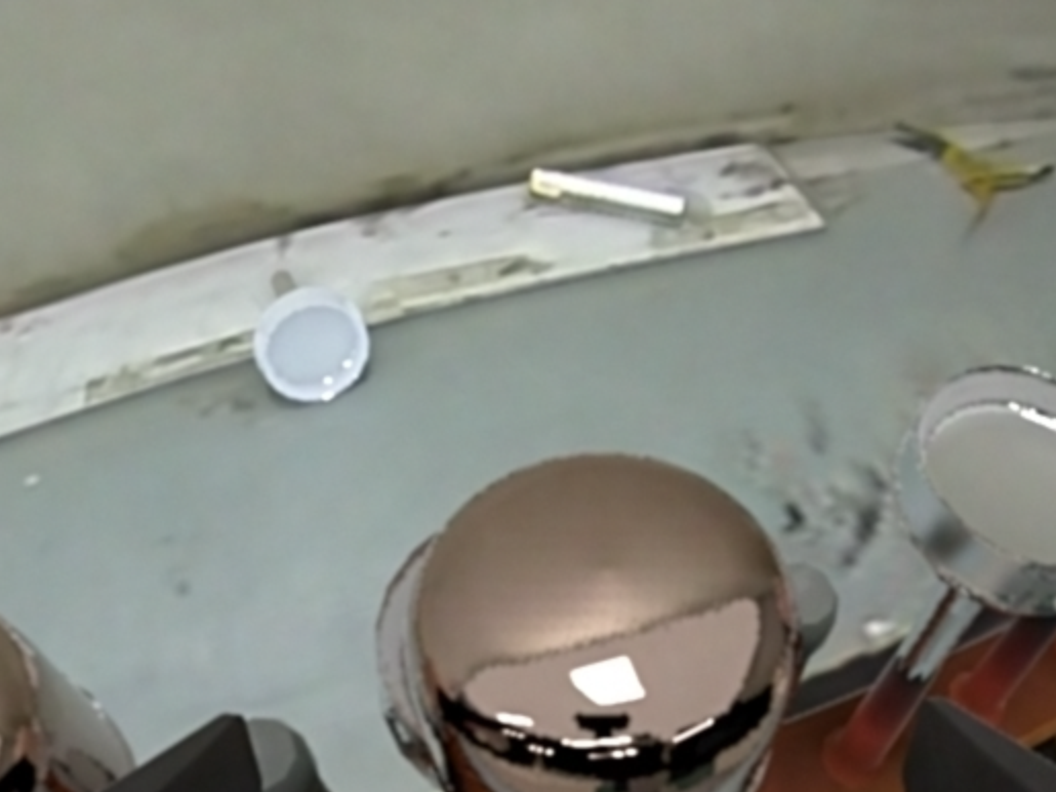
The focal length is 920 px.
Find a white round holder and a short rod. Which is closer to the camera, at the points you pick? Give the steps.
White round holder: at (300, 349), depth ≈ 42.1 cm
Short rod: at (573, 193), depth ≈ 51.4 cm
Comparison: 42.1 < 51.4
Closer to the camera: white round holder
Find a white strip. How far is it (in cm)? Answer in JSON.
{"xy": [376, 271], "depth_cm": 48.8}
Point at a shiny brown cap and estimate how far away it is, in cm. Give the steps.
Location: (626, 659)
Edges: (405, 665), (799, 665)
Apparent size = 799 - 405 = 394 px
Physical size ≈ 4.8 cm
Depth = focal length × physical size / apparent size = 920 × 4.8 / 394 = 11.2 cm
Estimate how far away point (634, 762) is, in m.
0.098
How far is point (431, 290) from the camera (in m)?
0.476
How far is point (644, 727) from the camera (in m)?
0.099
